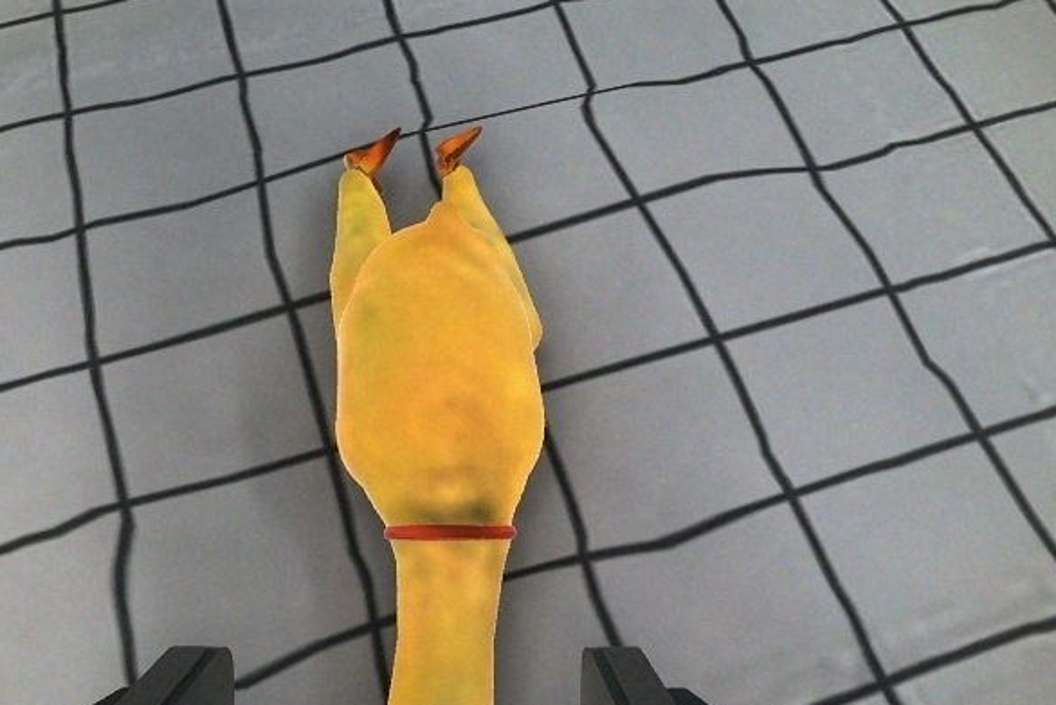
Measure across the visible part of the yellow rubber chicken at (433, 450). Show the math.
Physical span ≈ 3.8 cm
Opposite edges: (340, 454), (540, 447)
Span in pixels = sqrt((540 - 340)^2 + (454 - 447)^2) = 200 px
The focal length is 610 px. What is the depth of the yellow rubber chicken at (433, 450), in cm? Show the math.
Distance from the camera = focal length * physical span / span in pixels = 610 * 3.8 / 200 = 11.6 cm
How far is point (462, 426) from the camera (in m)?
0.109
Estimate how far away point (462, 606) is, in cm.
10.6
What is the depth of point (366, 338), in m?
0.114
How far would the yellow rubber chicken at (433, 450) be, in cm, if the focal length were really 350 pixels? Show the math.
Distance from the camera = focal length * physical span / span in pixels = 350 * 3.8 / 200 = 6.7 cm
